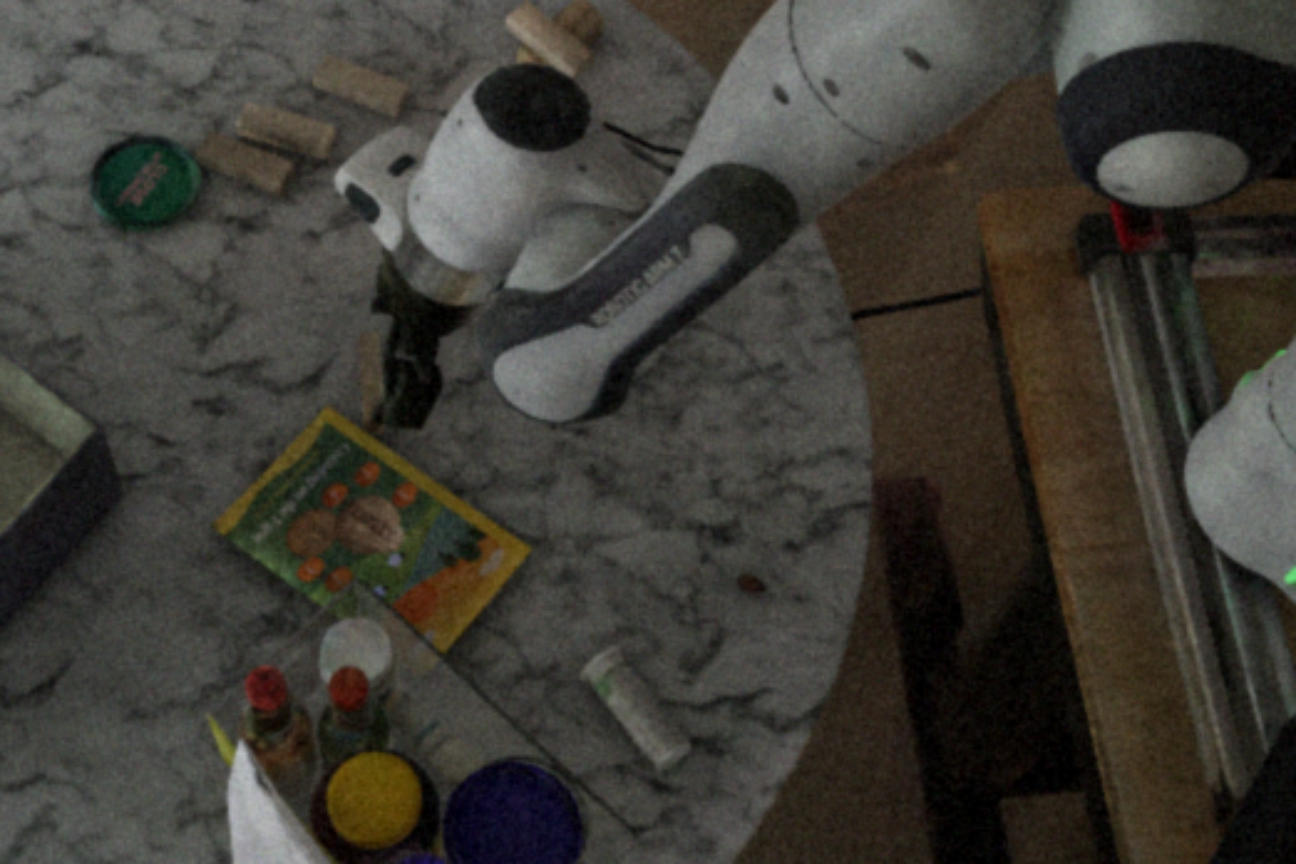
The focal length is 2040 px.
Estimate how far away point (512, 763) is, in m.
1.267
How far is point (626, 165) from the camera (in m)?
1.242
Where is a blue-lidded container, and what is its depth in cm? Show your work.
Position in the image: (515, 847)
Opposite edges: (441, 831), (583, 831)
Size in pixels = 583 - 441 = 142 px
True size ~ 8.6 cm
Distance = focal length * true size / size in pixels = 2040 * 8.6 / 142 = 123.5 cm
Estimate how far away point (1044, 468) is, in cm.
155.8
